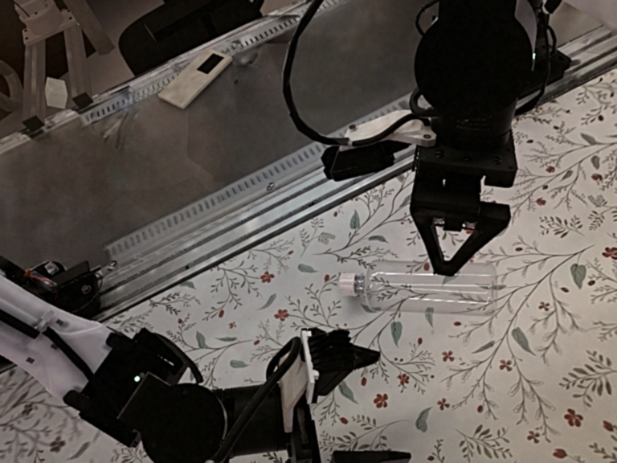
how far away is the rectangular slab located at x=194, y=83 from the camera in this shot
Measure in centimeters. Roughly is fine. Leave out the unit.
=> 92
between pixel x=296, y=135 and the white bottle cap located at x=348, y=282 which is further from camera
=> pixel x=296, y=135
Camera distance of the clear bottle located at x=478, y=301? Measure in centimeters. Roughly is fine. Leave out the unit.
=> 52
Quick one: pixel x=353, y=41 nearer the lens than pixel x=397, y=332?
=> no
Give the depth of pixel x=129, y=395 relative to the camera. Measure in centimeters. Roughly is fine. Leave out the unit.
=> 40
